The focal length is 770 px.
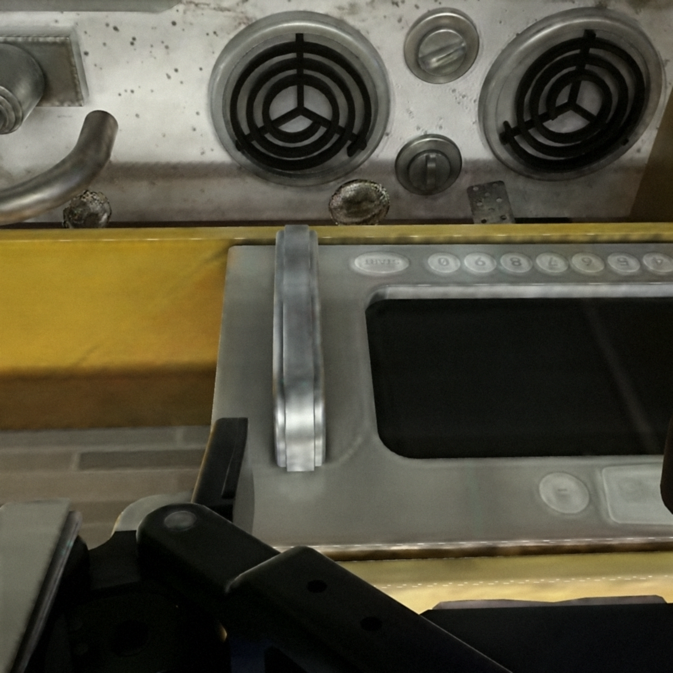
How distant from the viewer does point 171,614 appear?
0.357 feet

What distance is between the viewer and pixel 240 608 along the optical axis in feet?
0.301

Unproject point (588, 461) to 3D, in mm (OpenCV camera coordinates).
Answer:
(87, 43, 266)

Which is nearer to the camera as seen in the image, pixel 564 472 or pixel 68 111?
pixel 564 472

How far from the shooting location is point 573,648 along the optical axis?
0.292ft

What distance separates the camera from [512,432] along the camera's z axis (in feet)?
0.938

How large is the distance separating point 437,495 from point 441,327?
9.3cm

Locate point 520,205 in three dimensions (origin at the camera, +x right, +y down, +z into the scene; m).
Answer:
(0.154, -0.110, 0.643)

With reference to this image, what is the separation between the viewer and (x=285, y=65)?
0.534 meters

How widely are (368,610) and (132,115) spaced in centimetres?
54.8

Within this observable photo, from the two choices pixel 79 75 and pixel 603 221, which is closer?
pixel 79 75

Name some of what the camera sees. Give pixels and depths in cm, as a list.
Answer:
- tap spout (104,130): 43.1 cm
- perforated grey plate (494,192): 55.7 cm
- hob knob (450,50): 53.0 cm
- shiny oval utensil (357,200): 55.5 cm

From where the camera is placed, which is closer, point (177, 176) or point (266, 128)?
point (266, 128)

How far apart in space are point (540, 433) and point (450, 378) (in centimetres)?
4.1

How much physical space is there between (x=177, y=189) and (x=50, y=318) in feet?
0.848

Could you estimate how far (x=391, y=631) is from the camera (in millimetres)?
82

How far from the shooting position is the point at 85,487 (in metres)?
0.413

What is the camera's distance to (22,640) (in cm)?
8.7
